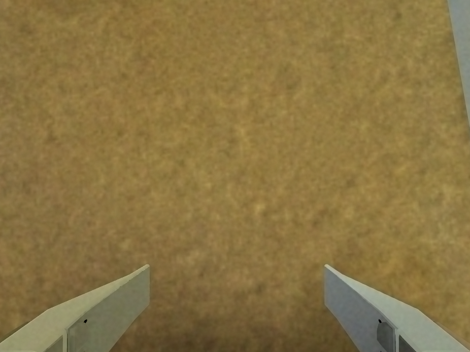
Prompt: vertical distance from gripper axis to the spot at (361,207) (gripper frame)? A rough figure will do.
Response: Around 3 centimeters up, I think.

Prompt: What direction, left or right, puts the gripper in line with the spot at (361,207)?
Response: Should be right.

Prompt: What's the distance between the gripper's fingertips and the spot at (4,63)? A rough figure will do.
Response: I estimate 28 centimeters.

